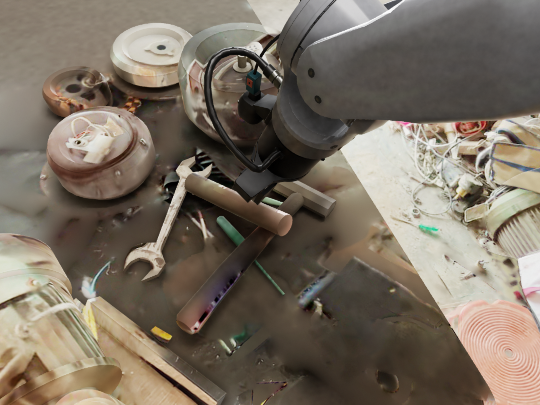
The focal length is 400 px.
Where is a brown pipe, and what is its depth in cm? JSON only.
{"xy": [265, 214], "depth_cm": 56.4}
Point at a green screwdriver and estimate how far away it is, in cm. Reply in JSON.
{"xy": [238, 238], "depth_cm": 60.8}
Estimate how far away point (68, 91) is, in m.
0.740
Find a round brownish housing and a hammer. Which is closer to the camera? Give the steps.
Round brownish housing: at (124, 153), depth: about 61.1 cm
Hammer: at (219, 289), depth: about 52.1 cm
Depths: 52.1 < 61.1
Closer: hammer
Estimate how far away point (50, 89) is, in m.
0.728
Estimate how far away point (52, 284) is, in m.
0.428
